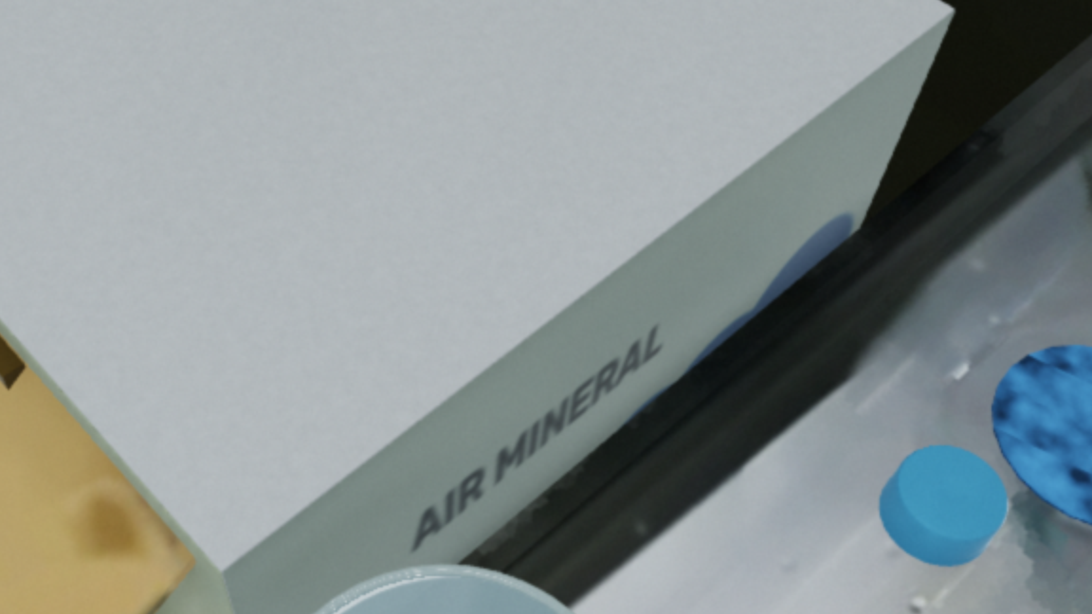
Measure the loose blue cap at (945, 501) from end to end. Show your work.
Real size ≈ 3.6 cm
Endpoints: (908, 555), (977, 456)
Size in the image = √((977 - 908)² + (555 - 456)²) = 121 px
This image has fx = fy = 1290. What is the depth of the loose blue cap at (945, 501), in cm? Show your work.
Depth = focal length × real size / size in the image = 1290 × 3.6 / 121 = 38.4 cm
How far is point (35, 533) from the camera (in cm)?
29.7
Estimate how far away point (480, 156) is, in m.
0.329
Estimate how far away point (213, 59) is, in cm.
34.9
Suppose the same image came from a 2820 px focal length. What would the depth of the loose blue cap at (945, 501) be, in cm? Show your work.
Depth = focal length × real size / size in the image = 2820 × 3.6 / 121 = 83.9 cm
